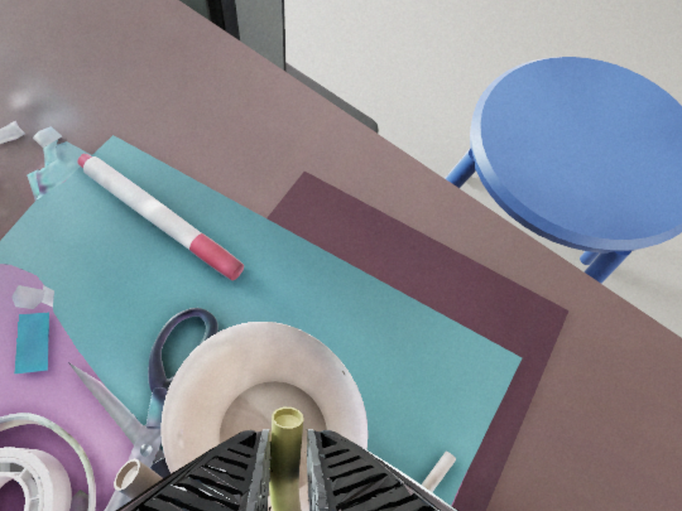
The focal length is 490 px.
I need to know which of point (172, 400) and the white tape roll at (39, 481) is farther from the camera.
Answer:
the white tape roll at (39, 481)
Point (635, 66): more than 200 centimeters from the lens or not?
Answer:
no
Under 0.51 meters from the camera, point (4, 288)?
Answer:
yes
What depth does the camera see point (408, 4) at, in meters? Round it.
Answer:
1.46 meters
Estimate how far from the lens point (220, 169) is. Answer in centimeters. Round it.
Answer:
32 centimeters
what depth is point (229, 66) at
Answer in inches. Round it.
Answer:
14 inches
